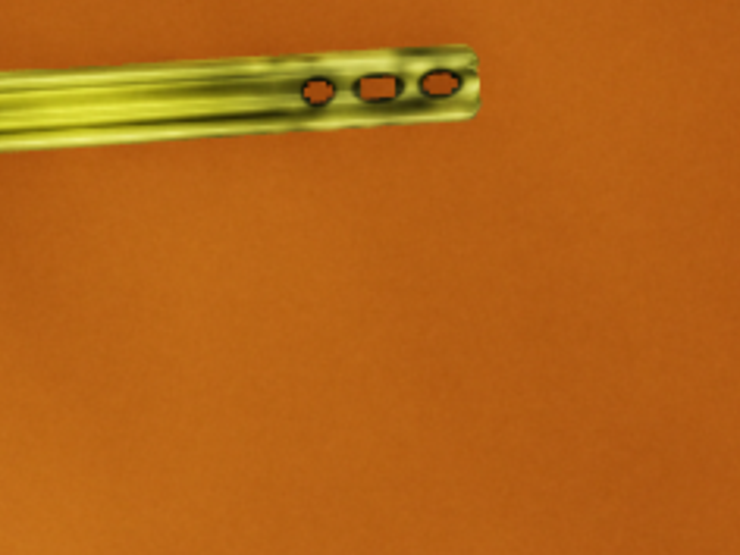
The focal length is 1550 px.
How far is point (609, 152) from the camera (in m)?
0.28
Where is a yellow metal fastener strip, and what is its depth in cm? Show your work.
Pixel: (105, 108)
Endpoints: (61, 69), (66, 146)
Size in pixels = √((66 − 61)² + (146 − 69)²) = 77 px
Real size ≈ 1.3 cm
Depth = focal length × real size ÷ size in pixels = 1550 × 1.3 ÷ 77 = 26.2 cm
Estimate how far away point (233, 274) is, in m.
0.27
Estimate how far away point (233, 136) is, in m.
0.27
